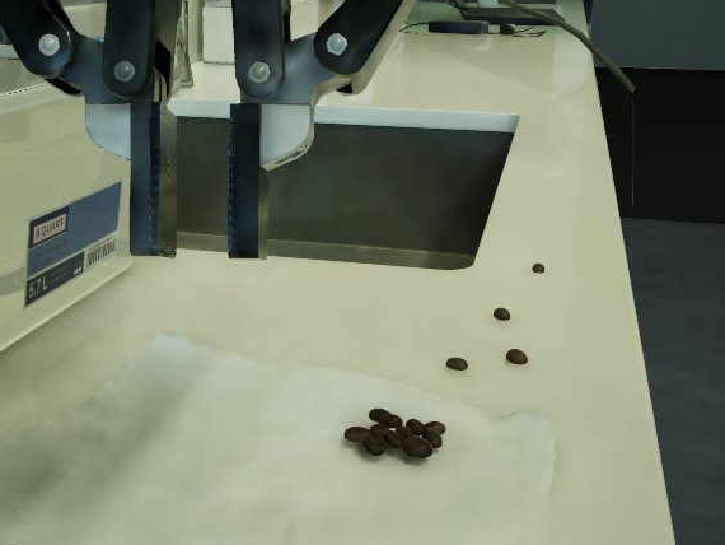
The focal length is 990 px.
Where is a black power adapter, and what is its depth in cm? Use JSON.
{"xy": [454, 28], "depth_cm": 199.8}
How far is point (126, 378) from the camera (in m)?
0.397
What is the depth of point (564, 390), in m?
0.399
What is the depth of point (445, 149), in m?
1.089
